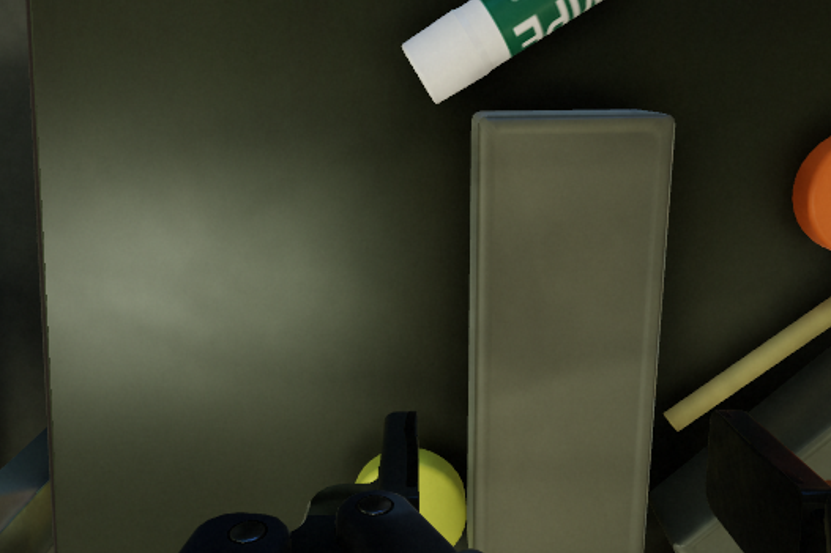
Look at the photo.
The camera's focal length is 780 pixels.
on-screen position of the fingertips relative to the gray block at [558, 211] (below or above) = below
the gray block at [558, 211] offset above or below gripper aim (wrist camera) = up by 4.6 centimeters
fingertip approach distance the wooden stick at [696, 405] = 5.2 centimeters
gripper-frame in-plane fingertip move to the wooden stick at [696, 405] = right by 4.9 centimeters, then down by 1.2 centimeters
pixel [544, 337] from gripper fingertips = 3.5 centimeters
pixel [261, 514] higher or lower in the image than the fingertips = lower
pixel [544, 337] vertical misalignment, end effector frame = up by 1.4 centimeters
